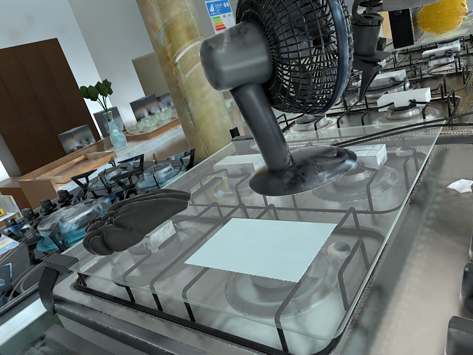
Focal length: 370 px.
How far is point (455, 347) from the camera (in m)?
0.24
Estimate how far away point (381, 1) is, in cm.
160.1
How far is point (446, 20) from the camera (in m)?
1.22
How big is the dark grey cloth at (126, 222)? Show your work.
Actual size ≈ 15.0 cm
Edges: (86, 249), (176, 189)
Apparent size = √((176 − 86)² + (249 − 189)²) = 108 px
